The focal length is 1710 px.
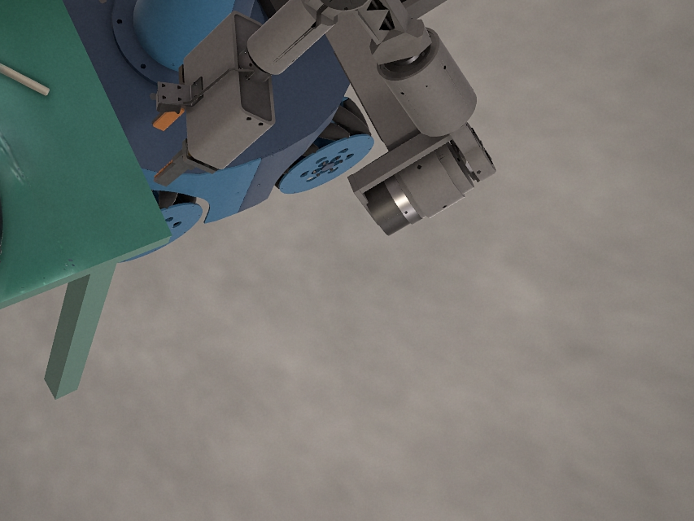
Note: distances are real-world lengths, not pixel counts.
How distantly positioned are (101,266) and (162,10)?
0.605m

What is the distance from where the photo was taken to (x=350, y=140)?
287.2cm

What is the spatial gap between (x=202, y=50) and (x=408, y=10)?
27.5 cm

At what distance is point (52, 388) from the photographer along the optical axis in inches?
108.52

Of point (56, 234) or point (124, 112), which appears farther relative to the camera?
point (124, 112)

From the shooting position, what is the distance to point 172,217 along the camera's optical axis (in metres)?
2.786

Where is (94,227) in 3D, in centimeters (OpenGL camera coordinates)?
(-31.8, 4.2, -215.5)

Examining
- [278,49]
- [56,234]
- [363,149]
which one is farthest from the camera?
[363,149]

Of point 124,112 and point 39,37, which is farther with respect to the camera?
point 124,112

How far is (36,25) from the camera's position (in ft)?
7.361

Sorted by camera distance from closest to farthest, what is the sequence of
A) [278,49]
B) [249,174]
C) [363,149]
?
1. [278,49]
2. [249,174]
3. [363,149]

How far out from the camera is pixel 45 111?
2200mm

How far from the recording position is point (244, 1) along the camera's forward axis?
259.3 centimetres

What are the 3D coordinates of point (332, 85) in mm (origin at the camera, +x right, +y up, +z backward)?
(-24, 288, -2805)

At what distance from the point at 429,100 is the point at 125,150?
1.953 feet

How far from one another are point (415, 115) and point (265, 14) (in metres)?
1.111

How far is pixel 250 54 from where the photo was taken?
65.76 inches

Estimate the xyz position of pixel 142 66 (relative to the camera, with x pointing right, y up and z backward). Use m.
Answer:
(-0.326, 0.310, -2.732)

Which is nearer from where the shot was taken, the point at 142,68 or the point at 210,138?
the point at 210,138

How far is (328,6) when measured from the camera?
1.632 meters

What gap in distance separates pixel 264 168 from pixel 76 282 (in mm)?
511

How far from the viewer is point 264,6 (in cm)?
282.1

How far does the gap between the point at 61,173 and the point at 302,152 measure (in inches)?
28.22
